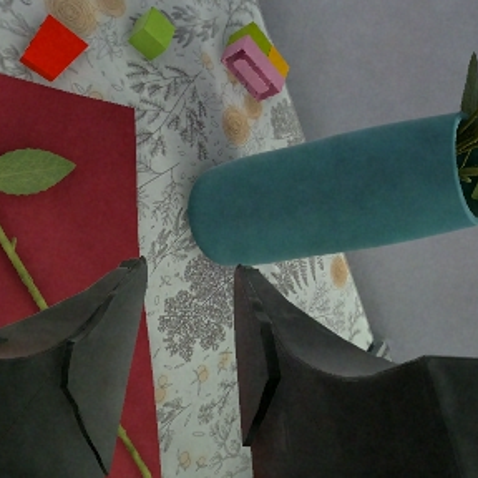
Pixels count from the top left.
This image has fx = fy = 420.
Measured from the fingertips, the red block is 24 cm away.
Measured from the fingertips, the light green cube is 27 cm away.
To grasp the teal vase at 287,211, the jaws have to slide right.
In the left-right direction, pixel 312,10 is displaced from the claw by 11 cm to the right.
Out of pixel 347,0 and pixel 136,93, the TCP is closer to pixel 136,93.
